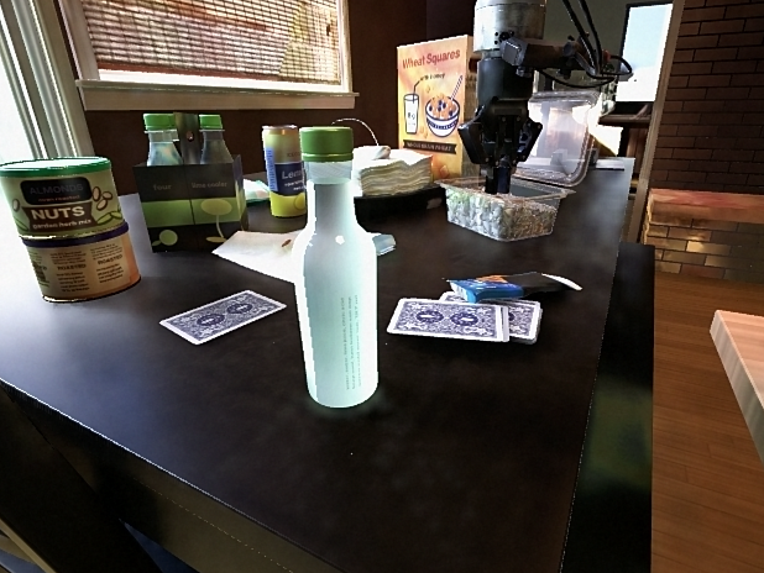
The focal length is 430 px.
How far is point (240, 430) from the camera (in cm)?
24.9
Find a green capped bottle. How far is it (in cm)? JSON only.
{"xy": [343, 264], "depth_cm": 22.8}
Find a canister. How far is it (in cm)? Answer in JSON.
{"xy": [90, 211], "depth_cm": 39.2}
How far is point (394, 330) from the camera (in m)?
0.330
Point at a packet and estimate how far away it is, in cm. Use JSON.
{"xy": [501, 288], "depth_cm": 39.1}
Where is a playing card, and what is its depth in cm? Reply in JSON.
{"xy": [414, 314], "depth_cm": 35.6}
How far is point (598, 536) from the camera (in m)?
0.505
